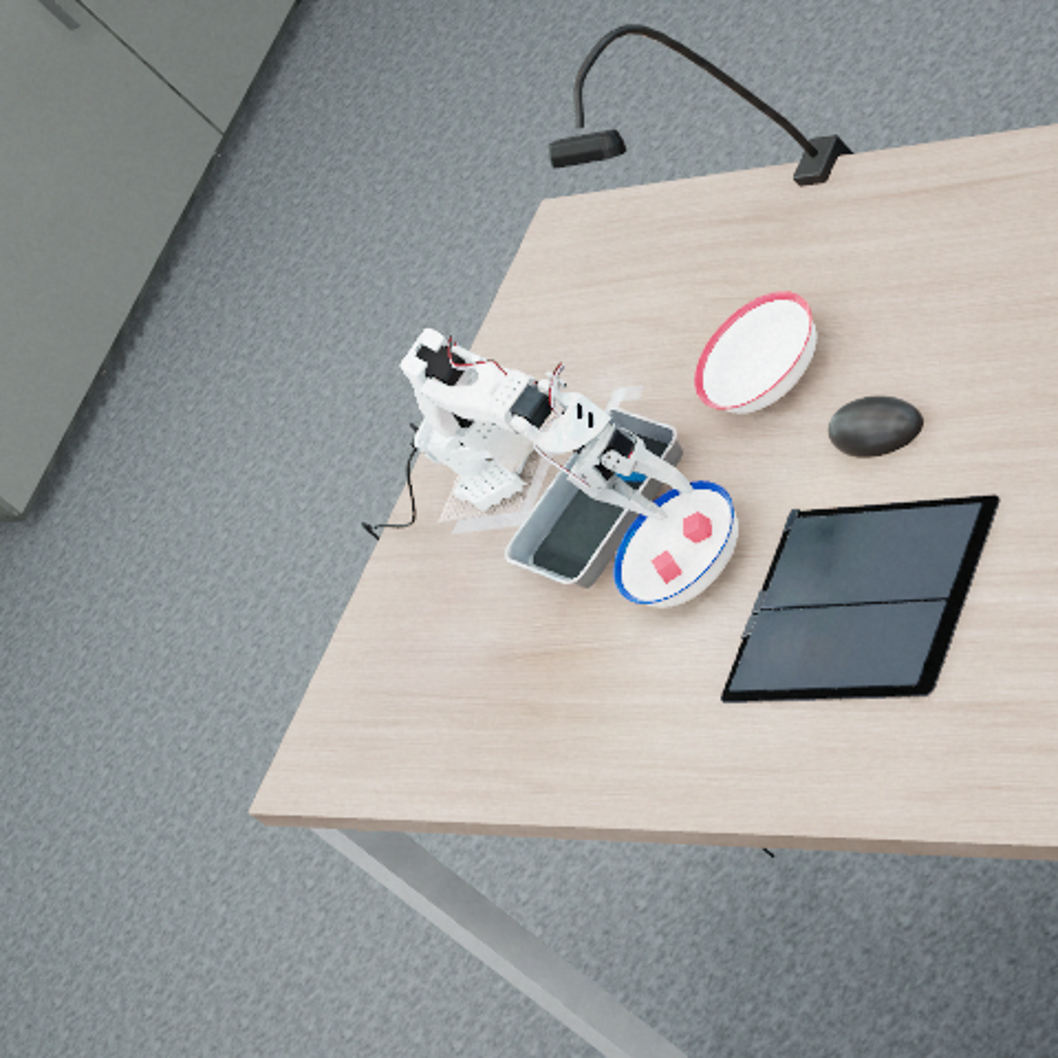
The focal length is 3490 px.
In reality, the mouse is 0.06 meters wide.
